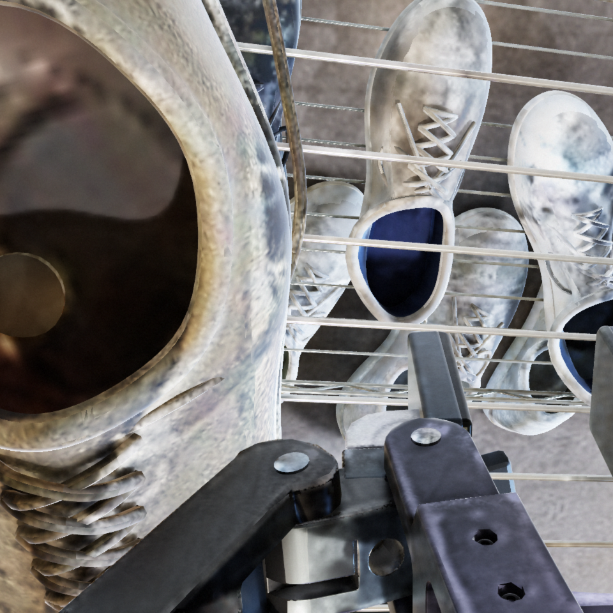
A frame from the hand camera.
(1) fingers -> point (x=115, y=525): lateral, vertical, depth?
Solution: 9.2 centimeters to the left, 5.9 centimeters down and 4.5 centimeters forward in the gripper frame.
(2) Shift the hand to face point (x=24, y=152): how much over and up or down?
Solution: You'd go 12.1 centimeters to the left and 2.5 centimeters up.
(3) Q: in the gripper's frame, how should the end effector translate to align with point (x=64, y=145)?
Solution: Go 11.0 centimeters to the left and 2.6 centimeters up.
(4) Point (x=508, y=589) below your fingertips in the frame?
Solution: Yes.
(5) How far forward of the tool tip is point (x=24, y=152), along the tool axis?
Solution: It's 9.9 centimeters.
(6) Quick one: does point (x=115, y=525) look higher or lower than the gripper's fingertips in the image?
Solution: Point (x=115, y=525) is lower in the image.
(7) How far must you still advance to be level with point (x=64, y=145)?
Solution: 10.1 centimeters forward.
